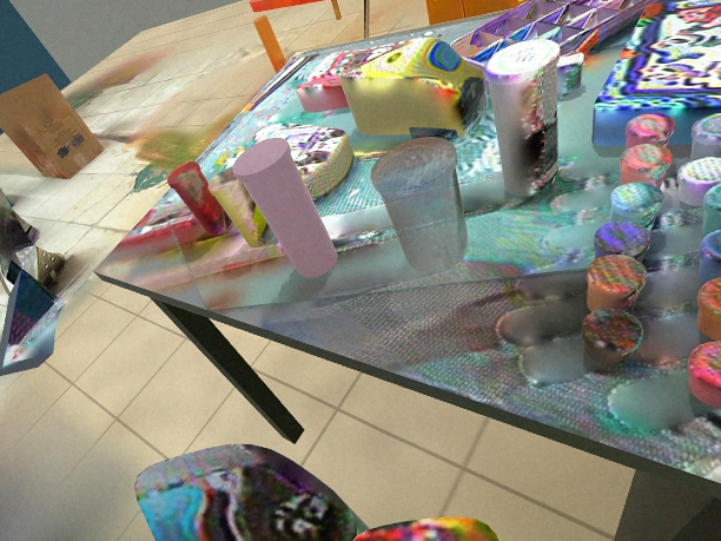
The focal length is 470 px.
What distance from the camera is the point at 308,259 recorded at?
0.45m

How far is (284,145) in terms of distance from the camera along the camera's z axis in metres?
0.40

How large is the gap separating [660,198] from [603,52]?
0.980ft

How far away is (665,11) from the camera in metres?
0.53

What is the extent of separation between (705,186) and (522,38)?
1.193 ft

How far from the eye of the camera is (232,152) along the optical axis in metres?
0.75

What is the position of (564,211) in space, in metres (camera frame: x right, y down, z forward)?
(0.169, -0.050, 0.427)

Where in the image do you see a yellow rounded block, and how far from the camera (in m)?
(392, 100), 0.575 m

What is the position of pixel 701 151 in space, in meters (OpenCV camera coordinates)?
(0.263, -0.093, 0.409)

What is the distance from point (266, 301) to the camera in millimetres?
469

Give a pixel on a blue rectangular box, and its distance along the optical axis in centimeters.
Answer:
(669,60), 46.8 centimeters

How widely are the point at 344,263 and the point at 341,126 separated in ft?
0.95

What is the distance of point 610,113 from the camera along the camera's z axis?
44.5cm

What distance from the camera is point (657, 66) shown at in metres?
0.47

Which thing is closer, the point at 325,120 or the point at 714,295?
the point at 714,295

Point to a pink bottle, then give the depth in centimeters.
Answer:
(279, 195), 40.0 centimeters

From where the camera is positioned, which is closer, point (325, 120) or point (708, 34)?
point (708, 34)

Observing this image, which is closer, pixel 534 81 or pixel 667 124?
pixel 534 81

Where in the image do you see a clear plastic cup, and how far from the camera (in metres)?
(424,202), 0.368 metres

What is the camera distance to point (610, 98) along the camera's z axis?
454 mm

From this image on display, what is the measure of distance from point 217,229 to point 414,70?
0.30 meters
